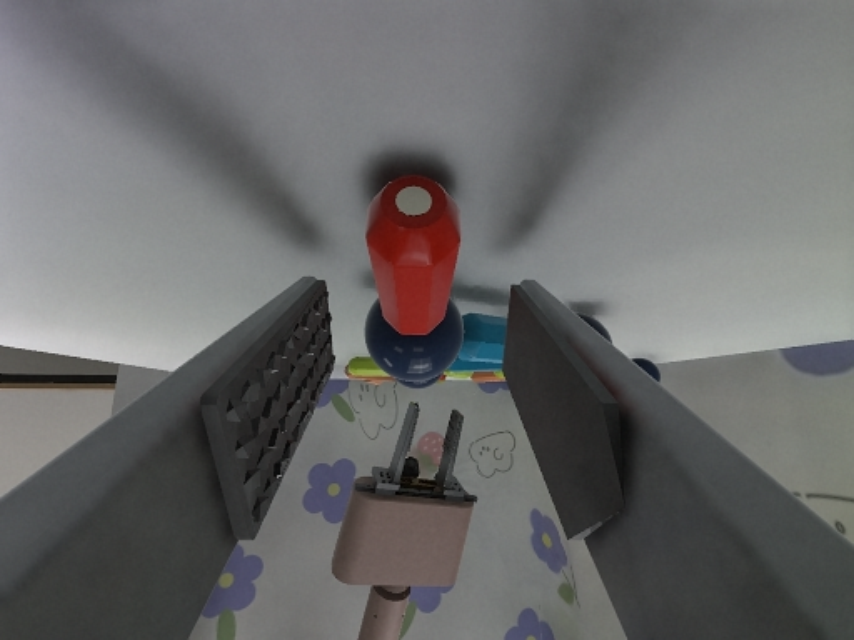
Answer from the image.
Query: Fingertips to the spot at (436, 369), what's the distance? Reply in plain English.
Result: 1.0 inches in a straight line.
Query: I'm the arm. In my wrist camera, how far is the spot at (758, 252) above or below where I'm pointing? Reply in plain English.
Result: The spot at (758, 252) is 0.6 inches up.
Query: How far in the gripper's pointing direction does the spot at (758, 252) lie beyond the fingertips? Reply in plain English.
Result: Around 0.6 inches forward.
